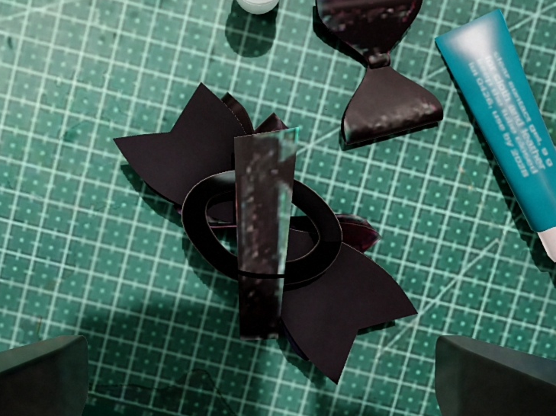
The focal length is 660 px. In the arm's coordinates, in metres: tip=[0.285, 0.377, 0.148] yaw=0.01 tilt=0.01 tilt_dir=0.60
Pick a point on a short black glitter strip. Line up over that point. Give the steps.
Short black glitter strip: at (261, 225)
Spot straight below the gripper: (260, 264)
Gap right in the picture ≈ 0.000 m
Gap up in the picture ≈ 0.011 m
Picture right, in the arm's axes = (cos(yaw), sin(yaw)) = (cos(0.01), sin(0.01)) = (1.000, 0.010)
Picture up, in the arm's axes = (-sin(yaw), cos(yaw)) = (-0.010, 1.000)
Move = gap right × picture right + gap up × picture up = 0.000 × (1.000, 0.010) + 0.011 × (-0.010, 1.000) = (0.000, 0.011) m
Goal = tip + move = (0.285, 0.377) + (0.000, 0.011) = (0.285, 0.388) m
Length of the move = √(0.000² + 0.011²) = 0.011 m
Lined up before moving (within 0.02 m)? 0.011 < 0.02, so yes
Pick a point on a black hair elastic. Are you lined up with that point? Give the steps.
Black hair elastic: at (201, 232)
Spot straight below the gripper: (260, 264)
Gap right in the picture ≈ -0.017 m
Gap up in the picture ≈ 0.009 m
Picture right, in the arm's axes = (cos(yaw), sin(yaw)) = (cos(0.01), sin(0.01)) = (1.000, 0.010)
Picture up, in the arm's axes = (-sin(yaw), cos(yaw)) = (-0.010, 1.000)
Move = gap right × picture right + gap up × picture up = -0.017 × (1.000, 0.010) + 0.009 × (-0.010, 1.000) = (-0.017, 0.009) m
Goal = tip + move = (0.285, 0.377) + (-0.017, 0.009) = (0.268, 0.386) m
Length of the move = √((-0.017)² + 0.009²) = 0.019 m
Lined up (within 0.02 m)? 0.019 < 0.02, so yes
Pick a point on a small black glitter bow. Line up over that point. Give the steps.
Small black glitter bow: at (385, 115)
Spot straight below the gripper: (260, 264)
Gap right in the picture ≈ 0.040 m
Gap up in the picture ≈ 0.043 m
Picture right, in the arm's axes = (cos(yaw), sin(yaw)) = (cos(0.01), sin(0.01)) = (1.000, 0.010)
Picture up, in the arm's axes = (-sin(yaw), cos(yaw)) = (-0.010, 1.000)
Move = gap right × picture right + gap up × picture up = 0.040 × (1.000, 0.010) + 0.043 × (-0.010, 1.000) = (0.040, 0.043) m
Goal = tip + move = (0.285, 0.377) + (0.040, 0.043) = (0.325, 0.420) m
Length of the move = √(0.040² + 0.043²) = 0.059 m
Lined up before moving (within 0.02 m)? 0.059 ≥ 0.02, so no
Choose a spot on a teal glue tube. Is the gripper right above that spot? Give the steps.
Teal glue tube: at (519, 132)
Spot straight below the gripper: (260, 264)
Gap right in the picture ≈ 0.082 m
Gap up in the picture ≈ 0.037 m
Picture right, in the arm's axes = (cos(yaw), sin(yaw)) = (cos(0.01), sin(0.01)) = (1.000, 0.010)
Picture up, in the arm's axes = (-sin(yaw), cos(yaw)) = (-0.010, 1.000)
Move = gap right × picture right + gap up × picture up = 0.082 × (1.000, 0.010) + 0.037 × (-0.010, 1.000) = (0.082, 0.038) m
Goal = tip + move = (0.285, 0.377) + (0.082, 0.038) = (0.367, 0.415) m
Length of the move = √(0.082² + 0.038²) = 0.090 m
Lined up (within 0.02 m)? 0.090 ≥ 0.02, so no
